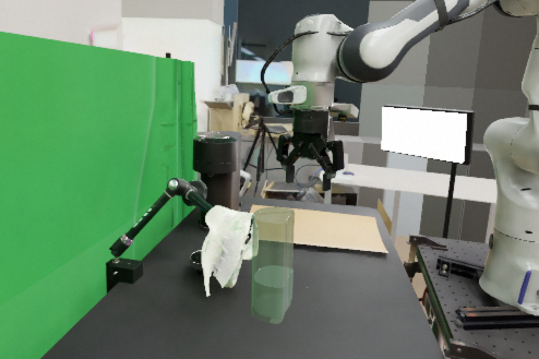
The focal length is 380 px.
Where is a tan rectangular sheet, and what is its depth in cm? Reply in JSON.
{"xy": [308, 222], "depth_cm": 133.4}
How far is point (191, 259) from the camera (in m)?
0.96
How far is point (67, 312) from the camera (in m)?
0.88
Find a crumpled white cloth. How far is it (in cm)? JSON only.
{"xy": [228, 232], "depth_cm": 84.2}
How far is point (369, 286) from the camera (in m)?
0.93
